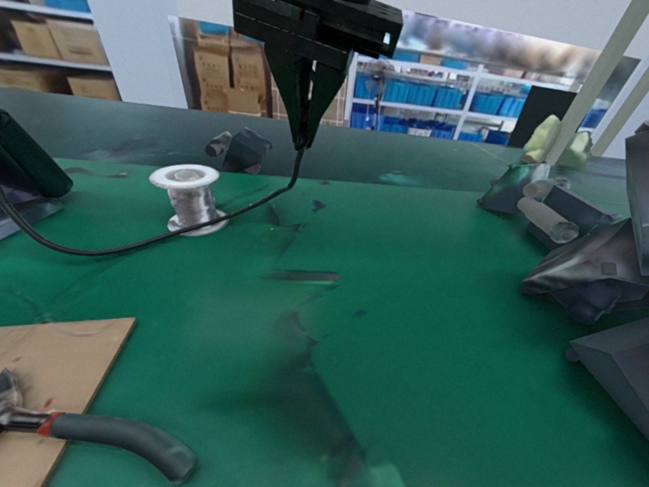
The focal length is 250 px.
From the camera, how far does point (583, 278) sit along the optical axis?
0.183m

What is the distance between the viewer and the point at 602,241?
0.591 feet

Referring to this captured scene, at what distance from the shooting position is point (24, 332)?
0.624 feet

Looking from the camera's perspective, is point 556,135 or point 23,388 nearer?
point 23,388

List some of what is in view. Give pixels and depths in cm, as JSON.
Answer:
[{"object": "black cord", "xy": [304, 119], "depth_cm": 20.5}]

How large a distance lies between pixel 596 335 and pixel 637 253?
70 mm

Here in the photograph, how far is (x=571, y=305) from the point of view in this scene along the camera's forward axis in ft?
0.685

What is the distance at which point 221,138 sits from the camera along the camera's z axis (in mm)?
479

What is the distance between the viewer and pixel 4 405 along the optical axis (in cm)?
14.7

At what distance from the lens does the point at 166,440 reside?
138mm

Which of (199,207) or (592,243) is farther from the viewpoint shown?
(199,207)

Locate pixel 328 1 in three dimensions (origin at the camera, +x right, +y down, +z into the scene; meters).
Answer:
(0.003, -0.126, 0.129)

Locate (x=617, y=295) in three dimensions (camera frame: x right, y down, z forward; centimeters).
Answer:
(25.7, 4.5, 19.4)

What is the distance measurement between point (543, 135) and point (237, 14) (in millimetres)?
1037

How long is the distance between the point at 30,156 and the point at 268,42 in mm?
300

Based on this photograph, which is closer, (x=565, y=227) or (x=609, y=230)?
(x=609, y=230)

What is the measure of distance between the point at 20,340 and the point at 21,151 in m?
0.203

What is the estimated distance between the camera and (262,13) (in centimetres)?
13.8
